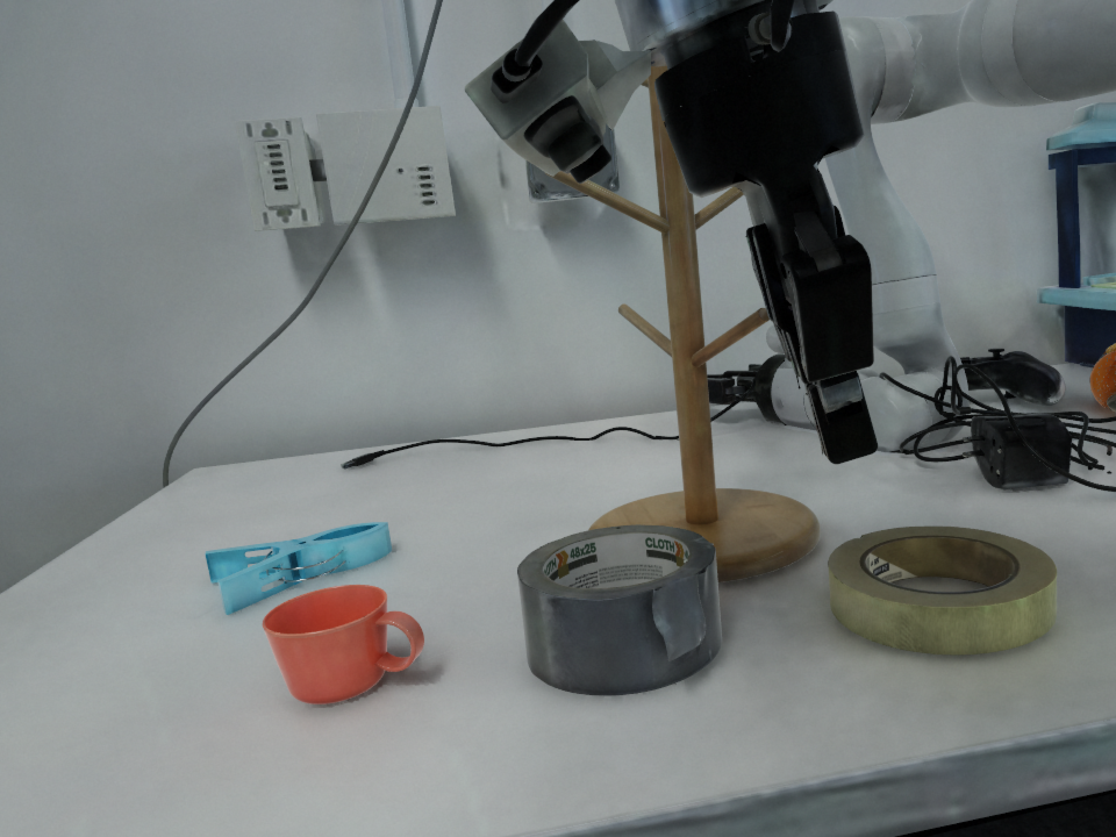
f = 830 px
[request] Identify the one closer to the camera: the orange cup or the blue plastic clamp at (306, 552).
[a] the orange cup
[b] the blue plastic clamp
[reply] a
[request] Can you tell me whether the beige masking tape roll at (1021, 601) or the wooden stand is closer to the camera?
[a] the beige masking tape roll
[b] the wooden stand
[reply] a
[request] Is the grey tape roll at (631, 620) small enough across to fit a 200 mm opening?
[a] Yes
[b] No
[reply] a
